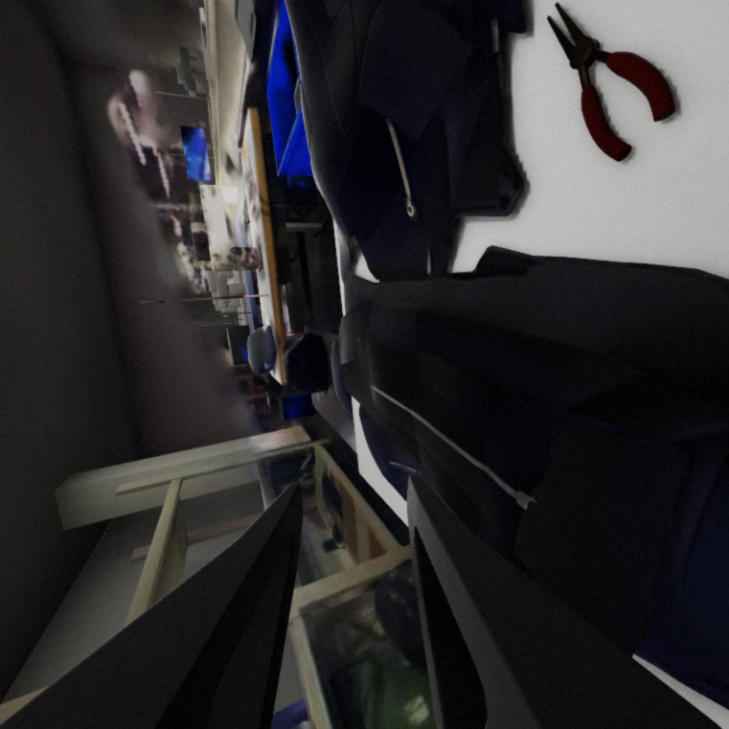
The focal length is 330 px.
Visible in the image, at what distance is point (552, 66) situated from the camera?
23.4 centimetres

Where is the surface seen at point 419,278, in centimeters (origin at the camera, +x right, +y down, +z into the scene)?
(6.9, -10.8, 41.5)

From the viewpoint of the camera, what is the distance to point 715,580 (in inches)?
6.32

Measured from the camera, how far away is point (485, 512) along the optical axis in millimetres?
290

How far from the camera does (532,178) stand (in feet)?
0.852

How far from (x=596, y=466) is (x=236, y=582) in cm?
20.5

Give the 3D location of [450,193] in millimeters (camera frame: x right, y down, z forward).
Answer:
(84, -166, 323)

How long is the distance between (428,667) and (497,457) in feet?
0.669

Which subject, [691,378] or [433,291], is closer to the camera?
[691,378]

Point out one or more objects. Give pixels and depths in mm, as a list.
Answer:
- red handled pliers (611,144): 199 mm

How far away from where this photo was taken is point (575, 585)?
0.201 meters

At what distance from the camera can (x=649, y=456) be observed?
6.73 inches

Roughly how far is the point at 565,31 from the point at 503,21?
2.01 inches

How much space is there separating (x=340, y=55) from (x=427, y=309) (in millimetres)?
292

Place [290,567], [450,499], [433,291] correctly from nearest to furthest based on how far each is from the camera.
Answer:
[290,567], [450,499], [433,291]

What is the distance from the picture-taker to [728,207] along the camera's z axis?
6.46 inches

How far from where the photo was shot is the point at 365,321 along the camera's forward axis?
0.558 m

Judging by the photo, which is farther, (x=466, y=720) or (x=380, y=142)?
(x=380, y=142)
